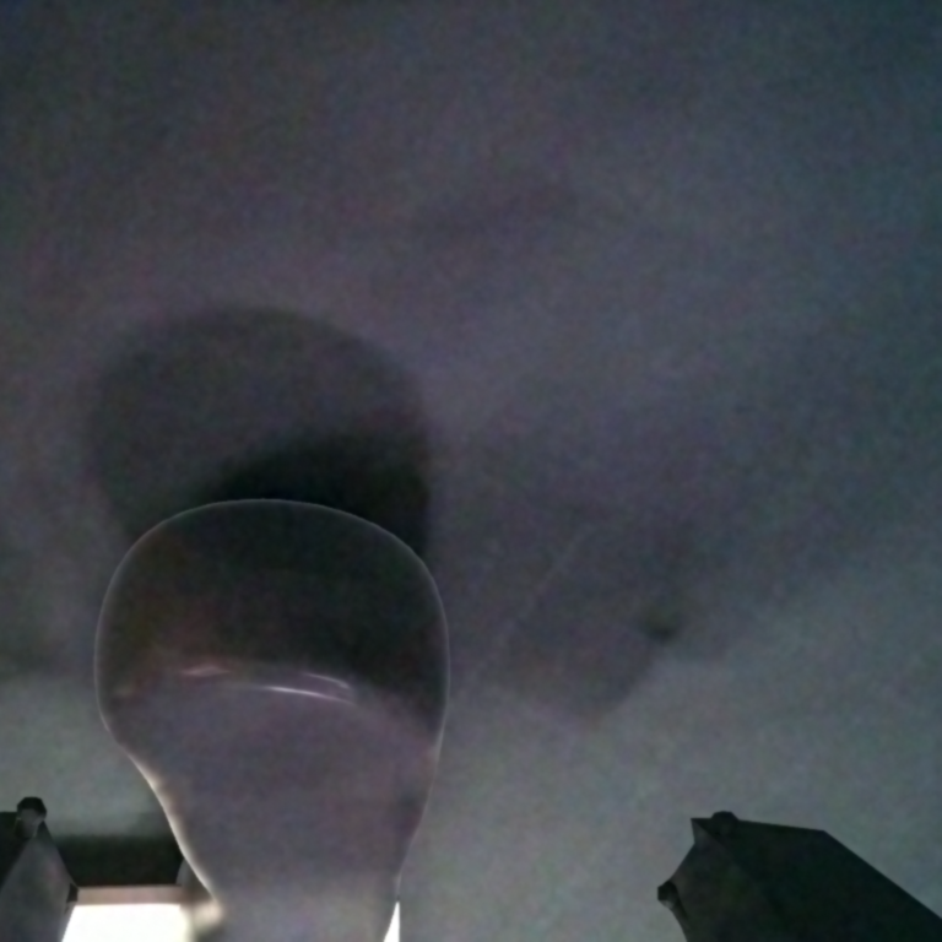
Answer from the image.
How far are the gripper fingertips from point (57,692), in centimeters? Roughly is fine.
2 cm
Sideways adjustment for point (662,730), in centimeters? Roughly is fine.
Right: 2 cm
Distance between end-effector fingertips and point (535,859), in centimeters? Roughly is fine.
3 cm
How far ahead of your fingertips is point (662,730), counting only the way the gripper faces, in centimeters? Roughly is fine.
1 cm
